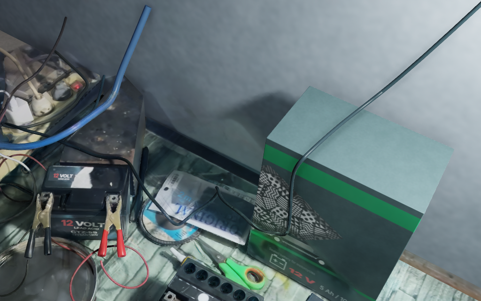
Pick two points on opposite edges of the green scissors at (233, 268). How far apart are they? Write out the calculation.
Physical size ≈ 10.7 cm
Edges: (200, 251), (264, 285)
Apparent size = √((264 − 200)² + (285 − 251)²) = 72 px
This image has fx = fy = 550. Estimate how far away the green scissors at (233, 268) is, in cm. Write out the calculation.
Depth = focal length × physical size ÷ apparent size = 550 × 10.7 ÷ 72 = 81.7 cm
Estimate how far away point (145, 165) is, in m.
0.90
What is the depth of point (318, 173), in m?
0.62
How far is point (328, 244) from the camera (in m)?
0.69
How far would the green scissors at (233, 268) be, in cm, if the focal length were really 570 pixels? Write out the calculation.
Depth = focal length × physical size ÷ apparent size = 570 × 10.7 ÷ 72 = 84.7 cm
